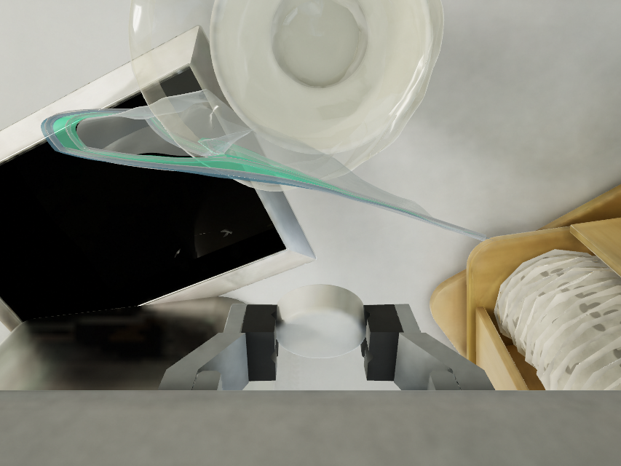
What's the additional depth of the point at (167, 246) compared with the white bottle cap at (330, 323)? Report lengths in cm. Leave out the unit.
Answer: 44.3
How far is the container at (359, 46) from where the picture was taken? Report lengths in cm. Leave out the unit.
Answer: 23.8
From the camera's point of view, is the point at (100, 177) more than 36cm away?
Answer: Yep
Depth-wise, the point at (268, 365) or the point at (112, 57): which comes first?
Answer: point at (268, 365)
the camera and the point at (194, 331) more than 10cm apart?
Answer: Yep
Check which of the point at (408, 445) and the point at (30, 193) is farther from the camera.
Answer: point at (30, 193)
